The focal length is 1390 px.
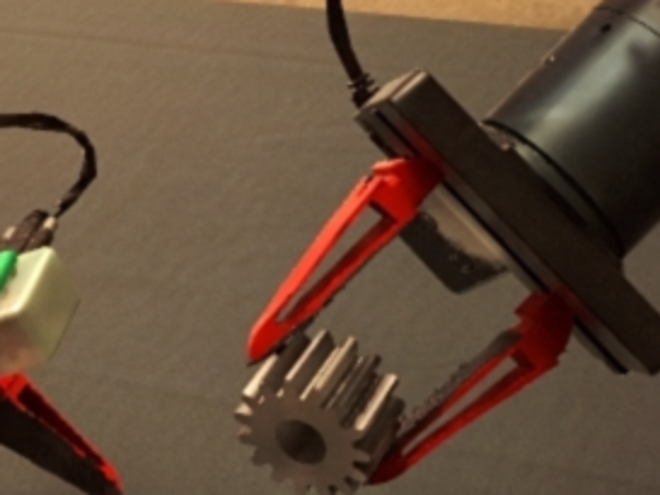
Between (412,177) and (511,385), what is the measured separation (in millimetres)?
67

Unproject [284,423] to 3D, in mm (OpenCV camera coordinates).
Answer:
(-13, 50, 391)

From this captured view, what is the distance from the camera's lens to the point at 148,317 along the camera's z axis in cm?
70.6

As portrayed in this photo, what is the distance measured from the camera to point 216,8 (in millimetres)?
1036

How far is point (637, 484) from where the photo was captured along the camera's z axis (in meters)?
0.60

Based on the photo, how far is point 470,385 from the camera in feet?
1.33

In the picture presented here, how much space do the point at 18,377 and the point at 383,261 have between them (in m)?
0.26

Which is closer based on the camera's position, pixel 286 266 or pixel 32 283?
pixel 32 283

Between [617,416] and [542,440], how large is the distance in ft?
0.13

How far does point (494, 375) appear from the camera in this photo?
0.66 metres

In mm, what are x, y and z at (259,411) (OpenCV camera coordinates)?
(-19, 46, 385)

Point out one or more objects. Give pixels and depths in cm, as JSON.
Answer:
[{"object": "silver gear", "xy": [320, 421], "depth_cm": 37.8}]

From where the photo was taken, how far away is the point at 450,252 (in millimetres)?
474

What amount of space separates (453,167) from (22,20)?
0.71 metres

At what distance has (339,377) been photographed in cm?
38.5

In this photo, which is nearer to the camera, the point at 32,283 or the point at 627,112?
the point at 627,112

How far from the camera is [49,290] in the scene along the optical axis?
0.46 metres
